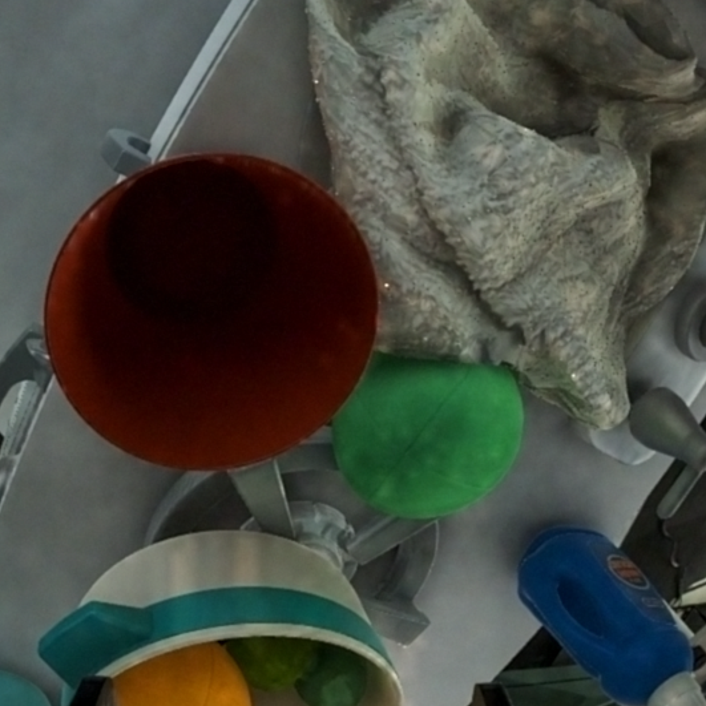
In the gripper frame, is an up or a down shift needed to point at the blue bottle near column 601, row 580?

down

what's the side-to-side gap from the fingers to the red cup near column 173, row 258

4.3 cm to the left

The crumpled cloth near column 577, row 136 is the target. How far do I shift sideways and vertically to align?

10.1 cm to the right, 14.2 cm up

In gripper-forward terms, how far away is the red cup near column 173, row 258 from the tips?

9.3 cm

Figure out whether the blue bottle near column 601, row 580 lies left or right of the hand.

right

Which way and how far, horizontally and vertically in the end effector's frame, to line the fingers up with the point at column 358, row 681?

2.1 cm to the right, 6.3 cm down

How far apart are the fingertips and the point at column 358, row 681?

10.2 cm

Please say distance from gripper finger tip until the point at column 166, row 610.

6.0 cm

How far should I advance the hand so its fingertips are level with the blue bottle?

12.3 cm

